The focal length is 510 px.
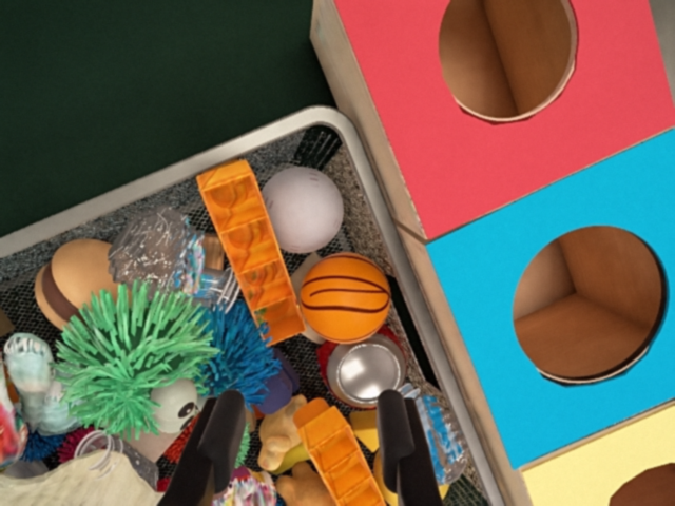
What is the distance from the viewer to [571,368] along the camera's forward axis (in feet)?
1.032

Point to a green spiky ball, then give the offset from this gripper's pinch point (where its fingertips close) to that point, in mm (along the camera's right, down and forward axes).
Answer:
(117, 361), offset (-110, 4, 95)

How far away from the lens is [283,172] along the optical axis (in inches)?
13.20

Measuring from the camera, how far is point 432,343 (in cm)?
32.8

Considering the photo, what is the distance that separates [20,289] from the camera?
37.5 cm

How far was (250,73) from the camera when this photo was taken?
14.12 inches

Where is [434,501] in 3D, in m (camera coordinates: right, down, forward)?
(0.024, 0.063, 0.129)

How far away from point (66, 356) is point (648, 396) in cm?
32.1

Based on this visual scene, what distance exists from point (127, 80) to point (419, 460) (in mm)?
323

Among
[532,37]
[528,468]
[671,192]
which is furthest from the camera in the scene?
[532,37]

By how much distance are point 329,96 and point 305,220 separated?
103 mm

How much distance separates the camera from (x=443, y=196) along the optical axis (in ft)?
0.768

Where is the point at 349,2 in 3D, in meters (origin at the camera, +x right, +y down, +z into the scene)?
(0.005, -0.106, 0.215)

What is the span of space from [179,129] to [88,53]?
0.077 metres

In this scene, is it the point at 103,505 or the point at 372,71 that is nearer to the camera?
the point at 372,71

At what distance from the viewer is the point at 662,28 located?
1100mm

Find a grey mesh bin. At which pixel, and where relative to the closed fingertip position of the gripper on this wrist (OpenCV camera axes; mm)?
[251, 142], offset (-41, -118, 115)

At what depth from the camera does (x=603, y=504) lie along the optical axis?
0.273 metres

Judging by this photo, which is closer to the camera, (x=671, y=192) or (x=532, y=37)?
(x=671, y=192)

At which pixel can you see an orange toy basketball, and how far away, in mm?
[347, 306], 309 mm
